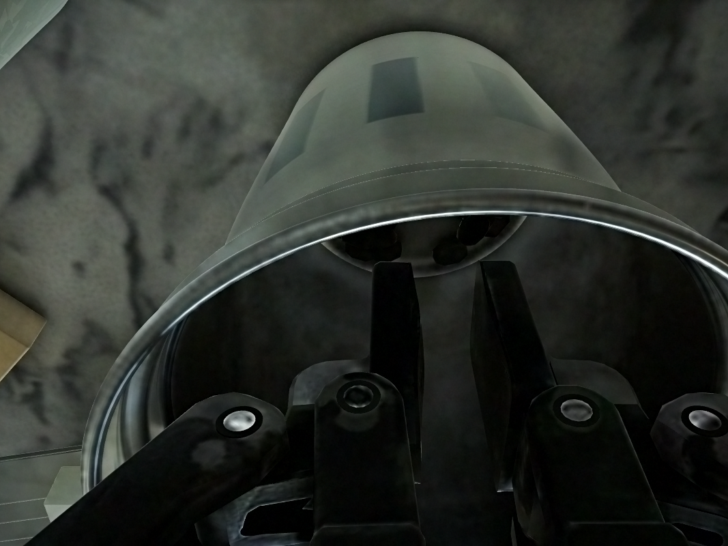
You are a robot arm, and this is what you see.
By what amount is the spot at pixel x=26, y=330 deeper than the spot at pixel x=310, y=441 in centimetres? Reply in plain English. 12.5 cm, approximately.
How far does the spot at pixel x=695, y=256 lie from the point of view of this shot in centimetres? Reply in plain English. About 7.9 cm from the camera.
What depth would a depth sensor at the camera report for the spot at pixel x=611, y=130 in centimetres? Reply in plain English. Around 20.1 cm.
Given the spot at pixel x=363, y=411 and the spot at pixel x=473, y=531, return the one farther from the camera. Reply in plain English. The spot at pixel x=473, y=531 is further away.
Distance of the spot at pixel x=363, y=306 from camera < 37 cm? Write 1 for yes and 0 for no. 1
